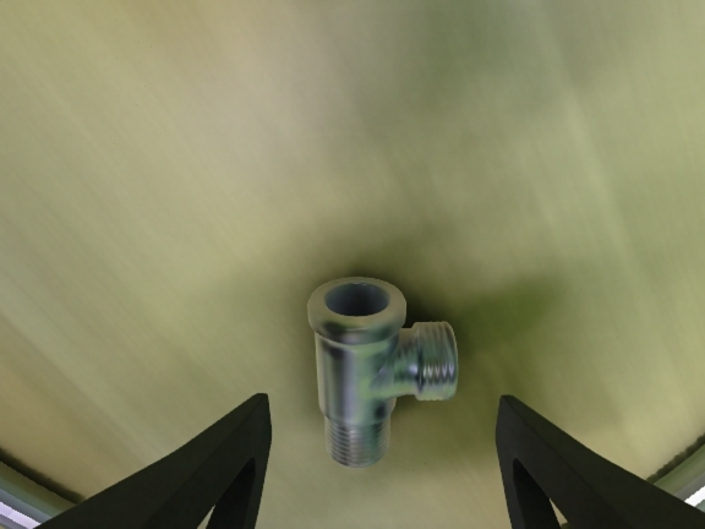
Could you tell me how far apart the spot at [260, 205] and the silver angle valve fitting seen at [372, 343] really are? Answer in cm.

approx 4.9 centimetres

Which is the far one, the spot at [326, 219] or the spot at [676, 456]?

The spot at [676, 456] is farther.

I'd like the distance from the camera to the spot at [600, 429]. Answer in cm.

Somewhere near 15.0 centimetres.

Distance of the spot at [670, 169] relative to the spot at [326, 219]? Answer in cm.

Close to 9.4 centimetres.

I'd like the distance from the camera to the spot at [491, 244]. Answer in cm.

I'd estimate 12.6 centimetres.

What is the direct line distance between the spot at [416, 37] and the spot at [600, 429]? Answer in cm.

About 13.8 centimetres, straight-line.

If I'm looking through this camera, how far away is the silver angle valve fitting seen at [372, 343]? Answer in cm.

Estimated at 11.3 centimetres.

